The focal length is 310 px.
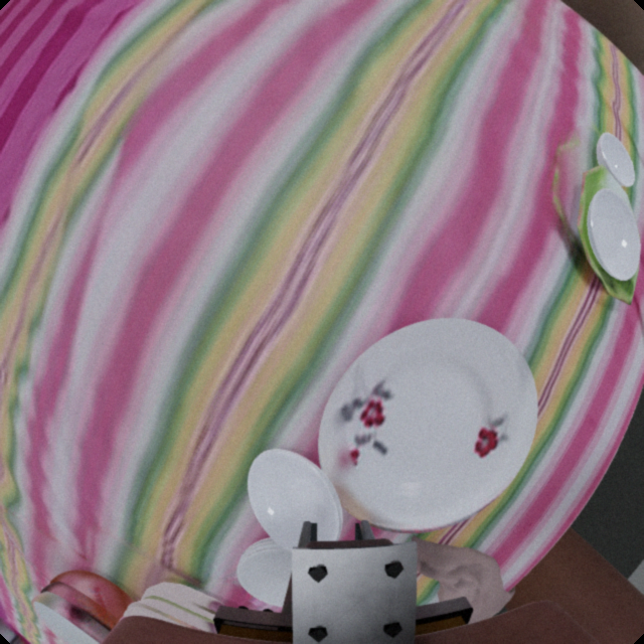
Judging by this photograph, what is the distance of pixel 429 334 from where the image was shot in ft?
0.590

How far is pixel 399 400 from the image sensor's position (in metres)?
0.193

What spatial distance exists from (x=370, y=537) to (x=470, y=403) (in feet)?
0.387

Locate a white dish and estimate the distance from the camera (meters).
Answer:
(616, 221), 0.176 meters

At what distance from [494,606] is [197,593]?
1.007 ft

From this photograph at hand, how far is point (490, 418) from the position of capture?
0.191 m

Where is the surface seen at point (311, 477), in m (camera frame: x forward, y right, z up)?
(0.182, -0.007, -0.100)

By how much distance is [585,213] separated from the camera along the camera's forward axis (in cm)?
18.3

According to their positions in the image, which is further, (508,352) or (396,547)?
(508,352)

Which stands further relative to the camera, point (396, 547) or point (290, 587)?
point (290, 587)

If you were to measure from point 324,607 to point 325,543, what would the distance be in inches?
0.74

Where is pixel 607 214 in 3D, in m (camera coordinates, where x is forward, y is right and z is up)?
(0.178, 0.251, 0.094)

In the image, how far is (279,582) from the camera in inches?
7.43

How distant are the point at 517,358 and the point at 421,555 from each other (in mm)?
171

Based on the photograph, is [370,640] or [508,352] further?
[508,352]

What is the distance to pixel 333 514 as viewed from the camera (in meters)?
0.166

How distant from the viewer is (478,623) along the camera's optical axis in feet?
0.157

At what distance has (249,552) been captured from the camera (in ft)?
0.593
